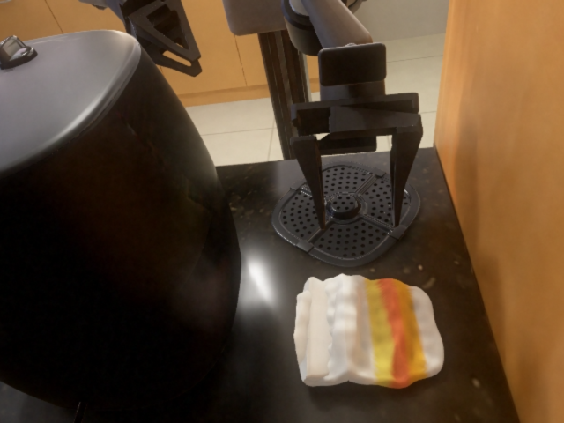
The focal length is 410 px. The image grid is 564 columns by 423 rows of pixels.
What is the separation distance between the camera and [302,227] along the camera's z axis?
19.00 inches

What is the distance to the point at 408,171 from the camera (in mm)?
321

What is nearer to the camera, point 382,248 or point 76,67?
point 76,67

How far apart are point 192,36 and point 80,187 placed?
0.351 m

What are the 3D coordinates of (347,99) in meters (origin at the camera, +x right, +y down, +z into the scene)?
(0.053, -0.090, 0.327)

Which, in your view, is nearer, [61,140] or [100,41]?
[61,140]

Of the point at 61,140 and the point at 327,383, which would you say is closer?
the point at 61,140

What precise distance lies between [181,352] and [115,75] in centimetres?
20.4

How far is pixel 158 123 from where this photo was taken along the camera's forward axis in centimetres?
27.7

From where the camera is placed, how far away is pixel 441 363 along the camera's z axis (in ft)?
1.118

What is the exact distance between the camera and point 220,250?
34.9 cm

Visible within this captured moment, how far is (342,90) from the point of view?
335 millimetres

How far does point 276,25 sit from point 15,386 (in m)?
0.756

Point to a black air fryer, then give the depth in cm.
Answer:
(77,221), 22.1 cm

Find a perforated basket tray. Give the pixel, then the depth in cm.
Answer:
[348, 218], 47.8 cm

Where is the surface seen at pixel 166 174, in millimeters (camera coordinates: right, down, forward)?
(-77, -25, 275)

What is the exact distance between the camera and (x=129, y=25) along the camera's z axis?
20.05 inches

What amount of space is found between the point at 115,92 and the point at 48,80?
5.2 centimetres

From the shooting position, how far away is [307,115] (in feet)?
1.139
